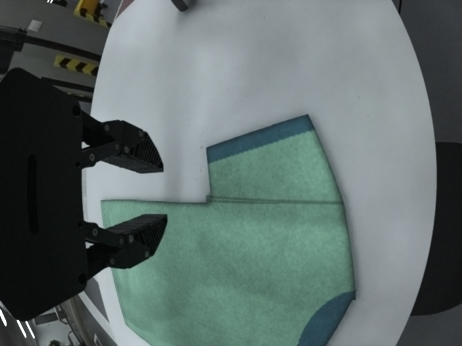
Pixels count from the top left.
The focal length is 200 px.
Is the spot at (186, 107) to the gripper's left or to its right?
Answer: right
Would the hand remain short of the spot at (170, 51) following a 2 centimetres forward move along its axis? Write 1 for yes and 0 for no.
Answer: 1
How far is the spot at (165, 108) from my fingertips? No need to be exact. Don't use digits.
Answer: twelve centimetres
